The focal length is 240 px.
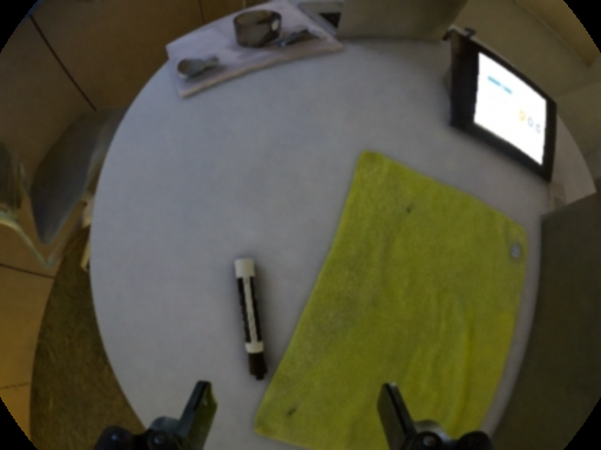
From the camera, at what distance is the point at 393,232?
257 mm

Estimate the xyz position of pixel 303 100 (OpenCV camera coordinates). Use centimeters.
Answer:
(0.4, -18.1, 31.3)

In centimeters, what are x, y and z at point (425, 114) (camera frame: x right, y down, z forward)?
(20.5, -18.2, 32.6)

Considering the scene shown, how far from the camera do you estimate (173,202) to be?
25.6 cm

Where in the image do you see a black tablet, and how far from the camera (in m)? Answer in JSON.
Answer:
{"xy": [480, 88], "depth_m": 0.288}

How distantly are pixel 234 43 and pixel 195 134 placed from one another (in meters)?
0.227

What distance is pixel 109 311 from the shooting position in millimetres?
211

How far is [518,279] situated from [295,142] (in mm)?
386

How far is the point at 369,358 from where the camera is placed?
8.43 inches

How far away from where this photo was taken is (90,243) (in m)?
0.233

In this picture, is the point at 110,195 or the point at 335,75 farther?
the point at 335,75

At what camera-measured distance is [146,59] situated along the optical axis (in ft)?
2.857

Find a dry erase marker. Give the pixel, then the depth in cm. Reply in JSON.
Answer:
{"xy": [244, 264], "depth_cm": 22.3}

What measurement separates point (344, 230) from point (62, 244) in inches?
31.50

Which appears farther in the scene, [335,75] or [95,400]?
[95,400]

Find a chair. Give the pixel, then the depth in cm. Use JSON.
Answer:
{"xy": [47, 198], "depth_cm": 48.2}

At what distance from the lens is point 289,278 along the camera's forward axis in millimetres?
239

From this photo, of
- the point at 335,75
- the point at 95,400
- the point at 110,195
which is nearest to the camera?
the point at 110,195

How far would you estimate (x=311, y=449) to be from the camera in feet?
0.592

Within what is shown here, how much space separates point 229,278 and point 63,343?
1.451 meters
